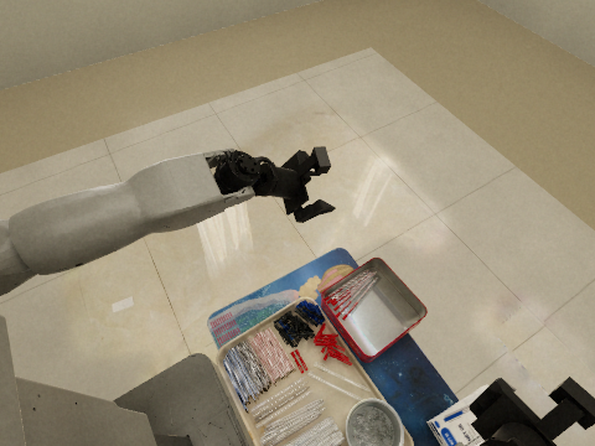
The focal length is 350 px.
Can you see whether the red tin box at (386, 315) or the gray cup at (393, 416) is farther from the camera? My answer is the red tin box.
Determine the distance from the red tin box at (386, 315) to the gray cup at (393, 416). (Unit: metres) About 0.232 m apart.
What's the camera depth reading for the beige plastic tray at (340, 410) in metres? 0.751 m from the camera.
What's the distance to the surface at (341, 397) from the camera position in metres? Approximately 0.765 m.
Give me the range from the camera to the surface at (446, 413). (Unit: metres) That's 0.709 m.
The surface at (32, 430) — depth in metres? Close to 0.376 m.
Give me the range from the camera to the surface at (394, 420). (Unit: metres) Its depth is about 0.700 m.
